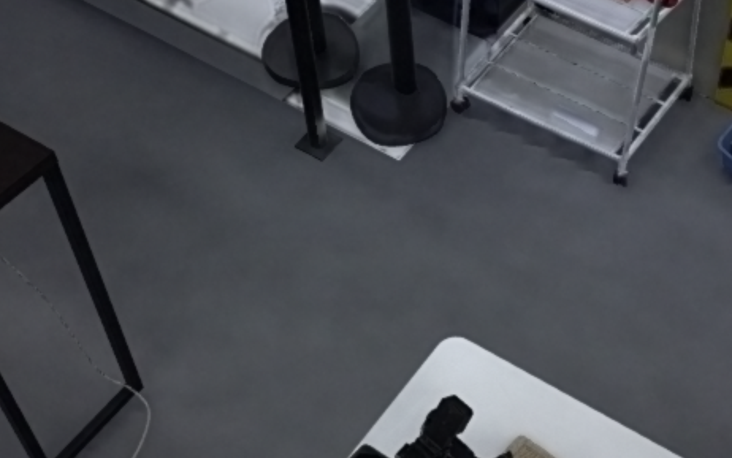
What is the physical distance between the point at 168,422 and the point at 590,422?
132.8cm

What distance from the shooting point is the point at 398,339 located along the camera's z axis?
339.4 cm

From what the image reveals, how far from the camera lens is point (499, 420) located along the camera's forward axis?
231.5cm

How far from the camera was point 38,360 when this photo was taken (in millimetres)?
3437

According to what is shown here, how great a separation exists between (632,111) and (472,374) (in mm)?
1324

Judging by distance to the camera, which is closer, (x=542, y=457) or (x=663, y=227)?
(x=542, y=457)

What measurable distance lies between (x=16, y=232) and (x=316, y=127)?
0.861 m

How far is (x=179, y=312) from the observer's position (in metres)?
3.497

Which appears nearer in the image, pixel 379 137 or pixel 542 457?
pixel 542 457

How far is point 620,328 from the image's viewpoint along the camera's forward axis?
3.364m

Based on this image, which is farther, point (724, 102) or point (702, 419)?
point (724, 102)

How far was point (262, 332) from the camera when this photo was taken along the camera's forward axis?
3440mm

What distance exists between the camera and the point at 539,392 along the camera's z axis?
92.26 inches

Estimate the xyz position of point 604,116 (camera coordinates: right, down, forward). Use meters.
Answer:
(0.662, -0.313, 3.707)

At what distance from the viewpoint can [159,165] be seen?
3822 millimetres

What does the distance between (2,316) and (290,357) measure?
772 mm

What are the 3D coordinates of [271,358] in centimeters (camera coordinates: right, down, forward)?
(-23.7, 32.7, 338.7)

